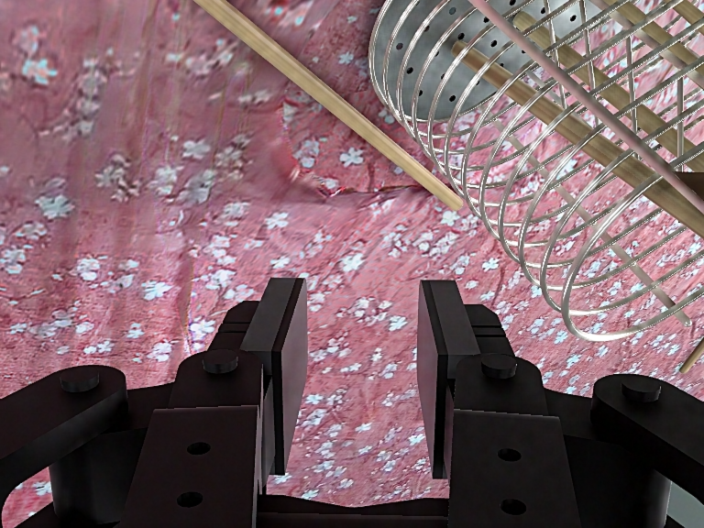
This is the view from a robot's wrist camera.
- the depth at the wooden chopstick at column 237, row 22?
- About 27.0 centimetres
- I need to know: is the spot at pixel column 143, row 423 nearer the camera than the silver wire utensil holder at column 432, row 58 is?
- Yes
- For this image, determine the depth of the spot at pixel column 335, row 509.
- About 8.5 centimetres
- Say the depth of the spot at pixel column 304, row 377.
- About 15.7 centimetres
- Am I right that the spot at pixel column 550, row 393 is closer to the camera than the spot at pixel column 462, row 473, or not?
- No
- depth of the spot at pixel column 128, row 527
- About 7.1 centimetres
